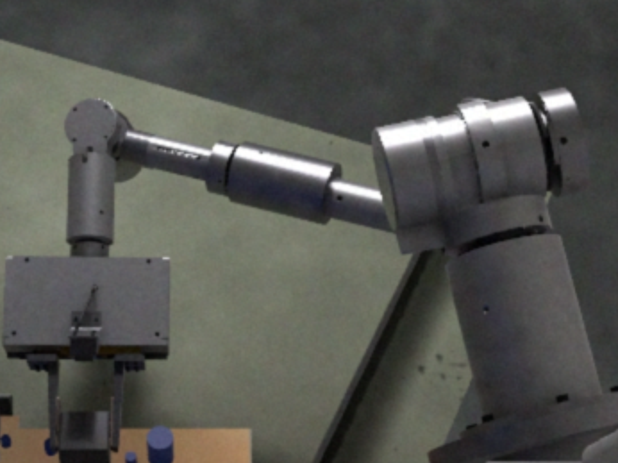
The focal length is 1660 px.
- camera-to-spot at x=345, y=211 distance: 1.5 m.
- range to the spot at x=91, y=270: 1.5 m.
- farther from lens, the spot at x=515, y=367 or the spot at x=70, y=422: The spot at x=70, y=422.
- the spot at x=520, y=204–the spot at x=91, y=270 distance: 0.5 m.
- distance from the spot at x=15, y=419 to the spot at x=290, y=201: 0.3 m.
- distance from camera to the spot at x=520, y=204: 1.1 m.
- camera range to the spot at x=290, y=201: 1.5 m.
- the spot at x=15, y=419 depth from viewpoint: 1.5 m.
